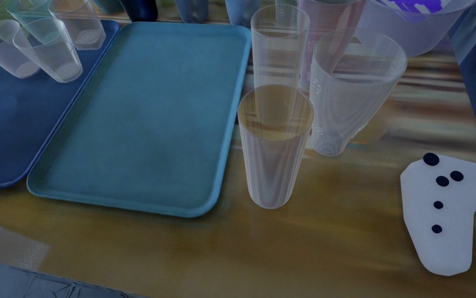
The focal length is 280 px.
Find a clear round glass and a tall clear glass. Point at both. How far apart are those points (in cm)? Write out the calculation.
Clear round glass: pixel (52, 51), depth ≈ 42.2 cm
Tall clear glass: pixel (362, 83), depth ≈ 32.2 cm
Difference across the image ≈ 43.1 cm
Depth difference = 42.2 − 32.2 = 10.0 cm
Straight-line distance = √(difference across the image² + depth difference²) = √(43.1² + 10.0²) = 44.2 cm
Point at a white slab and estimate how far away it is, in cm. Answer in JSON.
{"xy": [437, 246], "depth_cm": 26.7}
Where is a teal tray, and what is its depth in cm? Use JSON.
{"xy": [162, 122], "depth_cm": 41.9}
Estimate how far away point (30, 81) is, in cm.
49.0
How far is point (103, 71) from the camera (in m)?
0.486
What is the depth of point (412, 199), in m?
0.298
